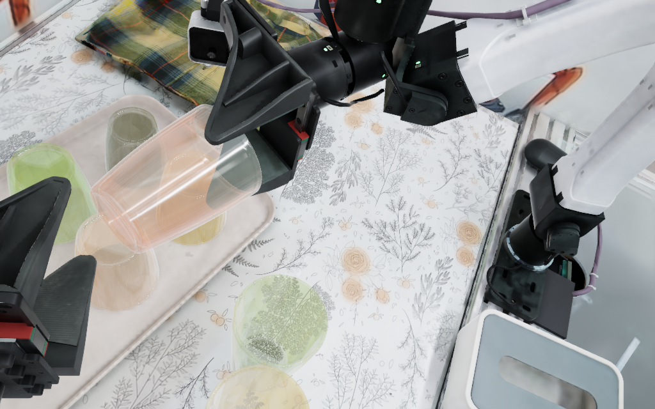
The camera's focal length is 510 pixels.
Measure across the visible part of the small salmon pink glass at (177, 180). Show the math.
Physical size ≈ 11.5 cm
Opposite edges: (107, 225), (246, 137)
Size in the image = √((246 - 107)² + (225 - 137)²) = 165 px
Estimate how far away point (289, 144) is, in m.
0.43
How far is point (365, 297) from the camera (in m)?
0.63
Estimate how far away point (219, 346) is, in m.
0.56
